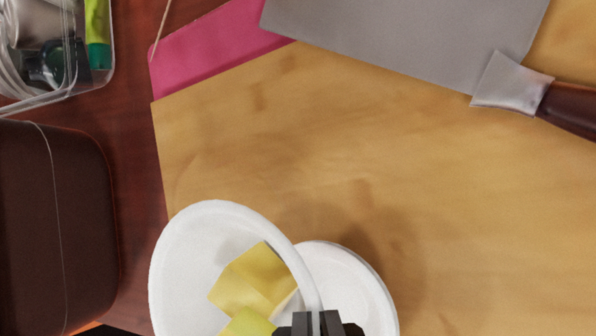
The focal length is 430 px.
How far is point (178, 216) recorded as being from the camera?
7.23 inches

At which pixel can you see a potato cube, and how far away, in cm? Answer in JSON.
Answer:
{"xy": [259, 270], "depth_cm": 17.4}

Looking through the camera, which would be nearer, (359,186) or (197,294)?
(197,294)

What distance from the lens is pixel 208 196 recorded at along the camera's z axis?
365 millimetres

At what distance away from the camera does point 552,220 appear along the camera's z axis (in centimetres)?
22.7

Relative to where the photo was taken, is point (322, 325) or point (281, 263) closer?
point (322, 325)

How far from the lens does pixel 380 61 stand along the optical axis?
0.886 ft

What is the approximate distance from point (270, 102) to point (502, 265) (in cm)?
18.9

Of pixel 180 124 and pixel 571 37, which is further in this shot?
pixel 180 124

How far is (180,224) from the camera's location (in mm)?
184

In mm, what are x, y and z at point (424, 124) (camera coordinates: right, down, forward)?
(76, -26, 261)

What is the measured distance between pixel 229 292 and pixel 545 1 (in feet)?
0.69

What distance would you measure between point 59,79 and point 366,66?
12.98 inches

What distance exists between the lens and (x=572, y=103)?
20.5 centimetres

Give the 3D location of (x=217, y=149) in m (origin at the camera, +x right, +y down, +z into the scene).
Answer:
(-0.067, -0.015, 0.357)

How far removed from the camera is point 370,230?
284 millimetres

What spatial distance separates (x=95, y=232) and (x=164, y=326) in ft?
0.90

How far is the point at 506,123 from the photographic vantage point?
9.33 inches
